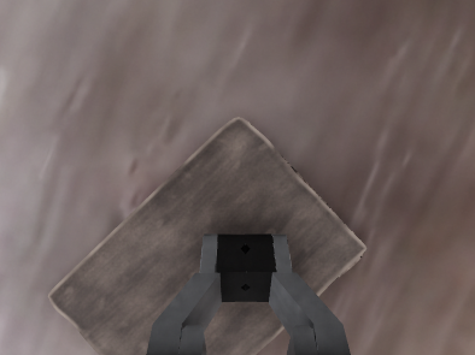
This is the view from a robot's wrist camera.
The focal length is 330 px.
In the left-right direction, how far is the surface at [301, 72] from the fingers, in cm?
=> Right: 2.3cm.
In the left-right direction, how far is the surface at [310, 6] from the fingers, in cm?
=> Right: 2.6cm.
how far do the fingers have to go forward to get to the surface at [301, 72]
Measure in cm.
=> 4.7cm.
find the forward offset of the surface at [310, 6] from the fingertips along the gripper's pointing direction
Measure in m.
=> 0.062m.
